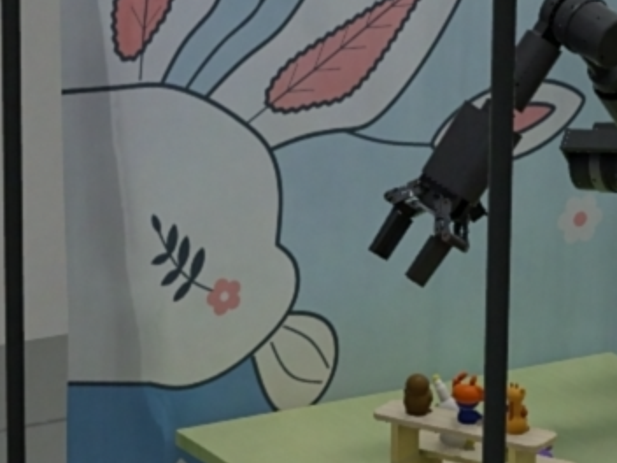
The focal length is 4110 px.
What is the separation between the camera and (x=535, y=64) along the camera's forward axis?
4.49 meters

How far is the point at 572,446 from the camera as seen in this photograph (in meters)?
4.70

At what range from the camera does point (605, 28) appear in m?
4.42

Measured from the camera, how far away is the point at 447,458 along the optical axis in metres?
4.39

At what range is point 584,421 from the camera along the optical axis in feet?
15.69

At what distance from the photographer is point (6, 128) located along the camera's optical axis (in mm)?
4585

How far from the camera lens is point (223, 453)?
4672 mm

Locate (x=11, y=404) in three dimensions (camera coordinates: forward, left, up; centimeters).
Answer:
(468.0, 33.7, -19.6)

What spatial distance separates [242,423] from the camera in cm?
476.8

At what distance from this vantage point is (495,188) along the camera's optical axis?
3565 mm

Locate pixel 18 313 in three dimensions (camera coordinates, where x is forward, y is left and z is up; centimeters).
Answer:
(464.8, 32.7, -9.2)

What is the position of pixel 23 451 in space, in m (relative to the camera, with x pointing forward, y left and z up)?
(4.701, 0.325, -0.251)
